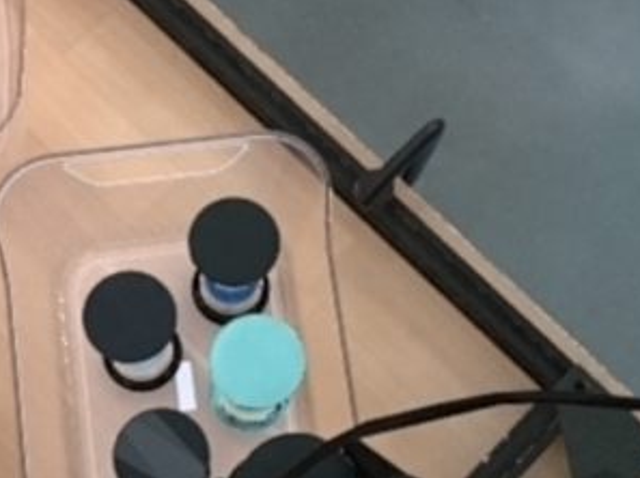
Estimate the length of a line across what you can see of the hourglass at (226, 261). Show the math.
True span ≈ 4.1 cm
Edges: (192, 261), (275, 261)
Span in pixels = 275 − 192 = 83 px
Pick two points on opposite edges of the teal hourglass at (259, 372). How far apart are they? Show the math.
True span ≈ 4.4 cm
Edges: (211, 372), (303, 372)
Span in pixels = 303 − 211 = 92 px
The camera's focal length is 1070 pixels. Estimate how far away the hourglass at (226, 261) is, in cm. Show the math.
Distance = focal length × true span ÷ span in pixels = 1070 × 4.1 ÷ 83 = 52.9 cm
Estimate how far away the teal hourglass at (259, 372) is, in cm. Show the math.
Distance = focal length × true span ÷ span in pixels = 1070 × 4.4 ÷ 92 = 51.2 cm
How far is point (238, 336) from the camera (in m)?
0.52
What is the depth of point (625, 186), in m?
1.48
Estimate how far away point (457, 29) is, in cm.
152.0
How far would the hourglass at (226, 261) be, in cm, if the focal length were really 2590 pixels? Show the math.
Distance = focal length × true span ÷ span in pixels = 2590 × 4.1 ÷ 83 = 127.9 cm
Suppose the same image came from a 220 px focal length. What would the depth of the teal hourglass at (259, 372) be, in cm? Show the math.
Distance = focal length × true span ÷ span in pixels = 220 × 4.4 ÷ 92 = 10.5 cm
